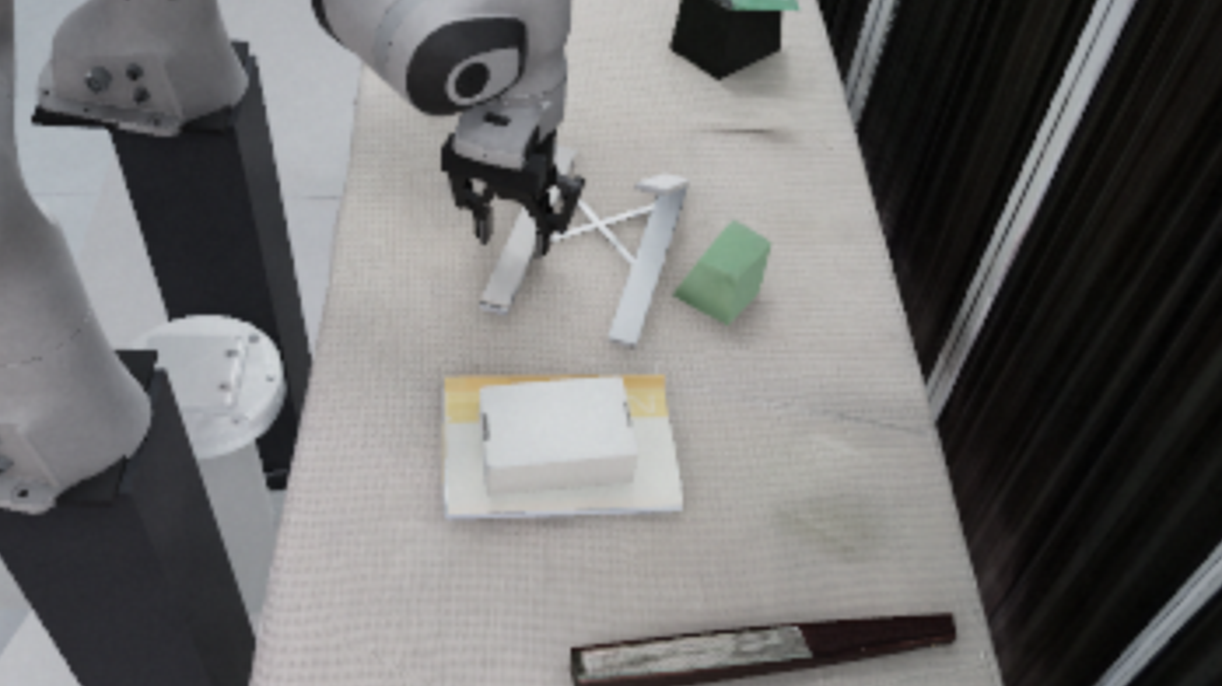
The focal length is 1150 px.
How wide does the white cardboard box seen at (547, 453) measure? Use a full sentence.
The white cardboard box seen at (547, 453) is roughly 133 mm across.
